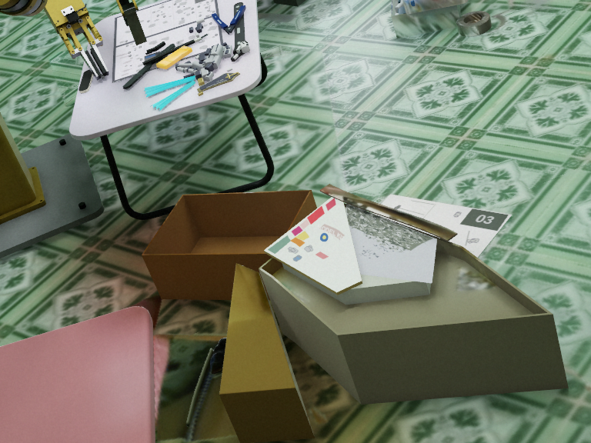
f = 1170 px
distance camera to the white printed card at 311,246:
2.10m
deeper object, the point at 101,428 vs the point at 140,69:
The point at 140,69
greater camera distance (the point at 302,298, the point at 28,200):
The point at 28,200
